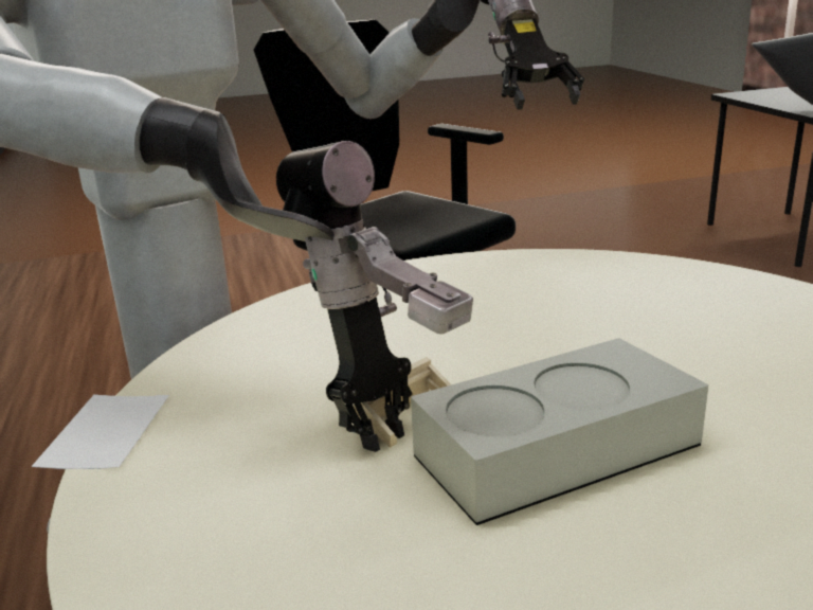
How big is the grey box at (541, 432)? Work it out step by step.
Actual span ≈ 27.6 cm
Opposite edges: (423, 466), (709, 386)
Span in the image = √((709 - 423)² + (466 - 386)²) = 297 px
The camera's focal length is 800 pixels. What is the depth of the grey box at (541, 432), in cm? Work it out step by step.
Depth = focal length · actual span / span in the image = 800 · 27.6 / 297 = 74.3 cm
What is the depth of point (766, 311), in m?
1.04
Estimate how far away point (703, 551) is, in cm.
63.8
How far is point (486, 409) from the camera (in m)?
0.73
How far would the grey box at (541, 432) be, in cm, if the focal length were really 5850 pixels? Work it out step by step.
Depth = focal length · actual span / span in the image = 5850 · 27.6 / 297 = 543.6 cm
